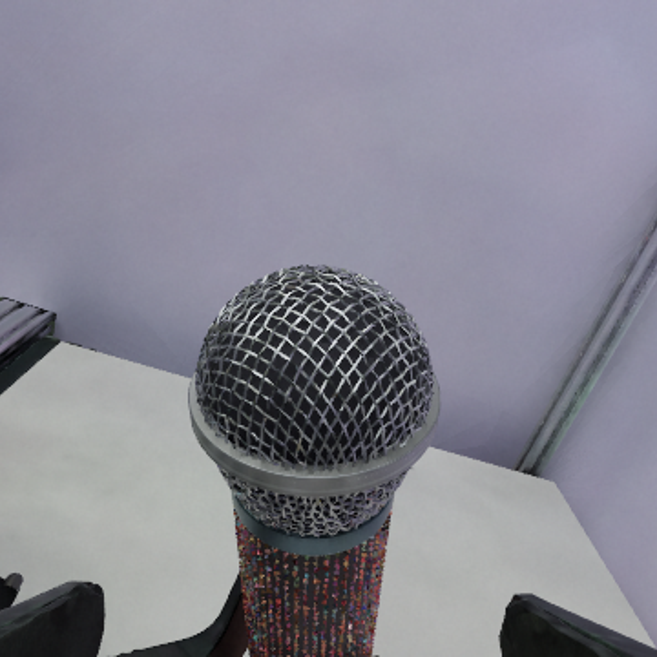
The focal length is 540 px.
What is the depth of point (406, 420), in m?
0.10
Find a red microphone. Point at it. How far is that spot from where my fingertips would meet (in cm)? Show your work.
Where the fingertips would meet: pixel (299, 582), depth ≈ 9.8 cm
Red microphone: pixel (272, 378), depth ≈ 9.2 cm
Forward = object depth - fingertip depth = 9.2 - 9.8 = -0.6 cm
Right of the fingertips ≈ -0.4 cm
Down from the fingertips ≈ -3.7 cm
Total distance = sqrt(forward^2 + right^2 + down^2) = sqrt((-0.6)^2 + (-0.4)^2 + (-3.7)^2) = 3.8 cm
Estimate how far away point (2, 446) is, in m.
0.51
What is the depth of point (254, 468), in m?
0.09
